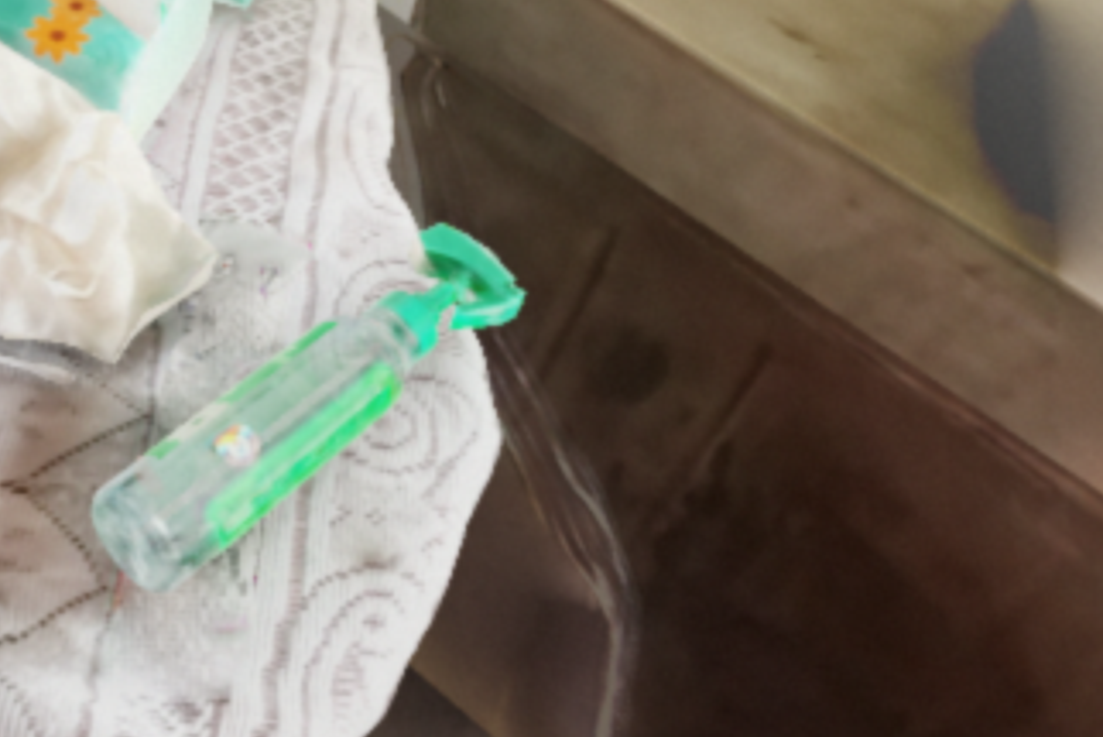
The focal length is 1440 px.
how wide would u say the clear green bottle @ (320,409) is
~3.5 centimetres.
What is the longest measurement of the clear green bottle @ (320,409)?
~11.0 centimetres.
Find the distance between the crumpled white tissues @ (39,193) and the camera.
~45.2 centimetres.
